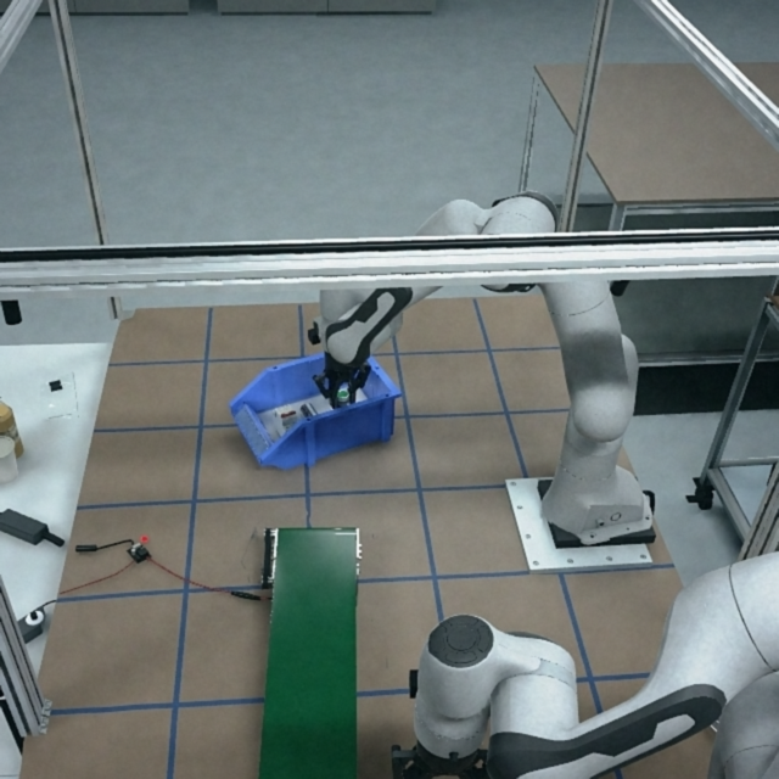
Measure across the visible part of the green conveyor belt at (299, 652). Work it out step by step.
Physical size ≈ 15.1 cm
Endpoints: (267, 652), (356, 653)
Size in the image = √((356 − 267)² + (653 − 652)²) = 89 px
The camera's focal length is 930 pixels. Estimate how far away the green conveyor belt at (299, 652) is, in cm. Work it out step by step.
Depth = focal length × physical size ÷ size in the image = 930 × 15.1 ÷ 89 = 157.8 cm
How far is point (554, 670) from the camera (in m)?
1.023
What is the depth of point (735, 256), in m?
1.068
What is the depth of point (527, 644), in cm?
103.7
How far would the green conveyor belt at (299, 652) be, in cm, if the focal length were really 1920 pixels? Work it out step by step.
Depth = focal length × physical size ÷ size in the image = 1920 × 15.1 ÷ 89 = 325.8 cm
